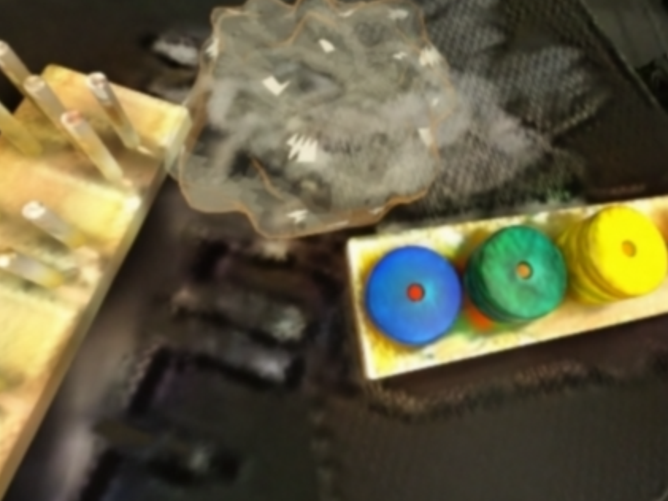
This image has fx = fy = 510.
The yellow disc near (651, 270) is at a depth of 7.1in.
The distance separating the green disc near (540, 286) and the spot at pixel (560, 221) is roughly 1.8in.
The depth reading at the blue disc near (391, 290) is 7.5in.
